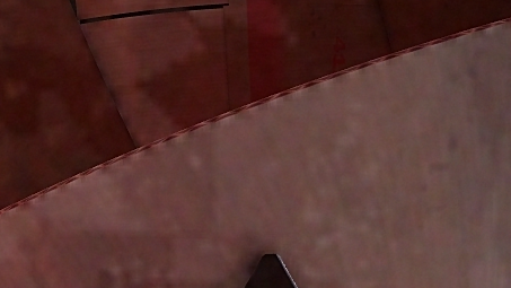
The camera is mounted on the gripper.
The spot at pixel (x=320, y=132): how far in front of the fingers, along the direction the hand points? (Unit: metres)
about 0.007 m

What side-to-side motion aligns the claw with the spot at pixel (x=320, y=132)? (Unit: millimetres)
right by 13 mm

